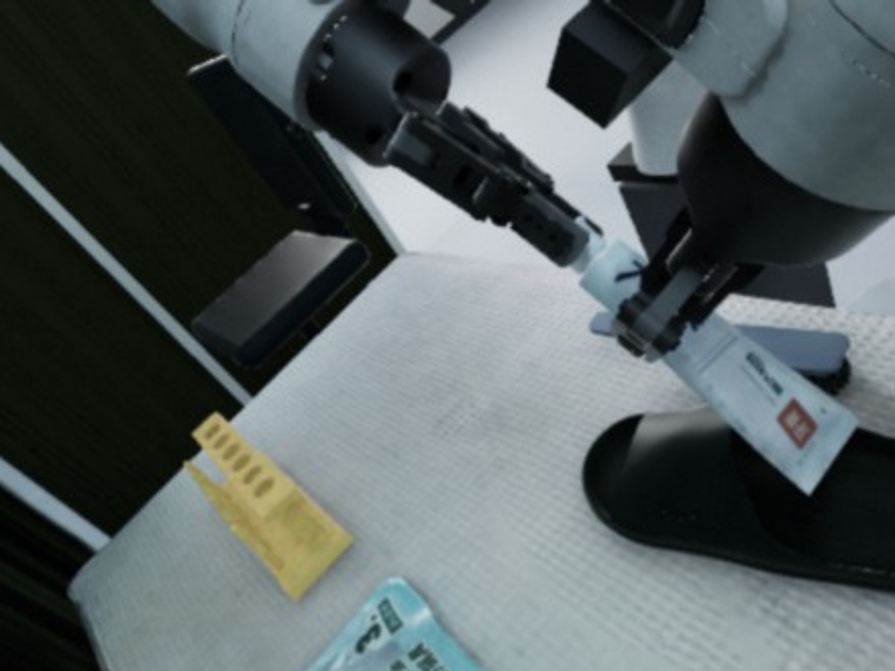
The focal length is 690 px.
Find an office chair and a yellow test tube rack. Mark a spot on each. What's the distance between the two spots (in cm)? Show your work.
Office chair: at (288, 174), depth ≈ 177.7 cm
Yellow test tube rack: at (274, 527), depth ≈ 67.8 cm
Offset across the image ≈ 73.9 cm
Depth offset = 177.7 - 67.8 = 109.9 cm
Total distance = sqrt(offset across the image^2 + depth offset^2) = sqrt(73.9^2 + 109.9^2) = 132.4 cm
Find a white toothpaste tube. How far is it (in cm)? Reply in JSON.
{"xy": [732, 382], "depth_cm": 35.0}
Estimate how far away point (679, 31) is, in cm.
19.2
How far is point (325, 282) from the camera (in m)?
1.710
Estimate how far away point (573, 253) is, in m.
0.352
